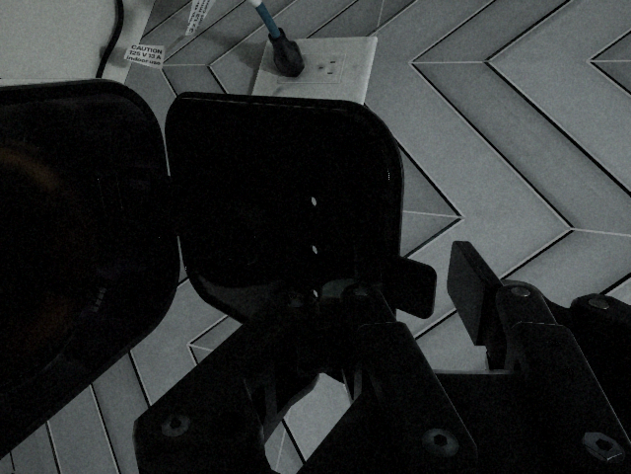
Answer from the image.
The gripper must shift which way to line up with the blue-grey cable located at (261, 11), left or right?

left

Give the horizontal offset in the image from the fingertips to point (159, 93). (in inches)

left: 9.0

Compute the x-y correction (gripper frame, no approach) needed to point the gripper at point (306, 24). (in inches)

left: 2.3 / up: 4.2

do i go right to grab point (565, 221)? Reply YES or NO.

YES.

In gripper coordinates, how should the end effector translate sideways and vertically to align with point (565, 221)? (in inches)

right: 5.8 / down: 1.6

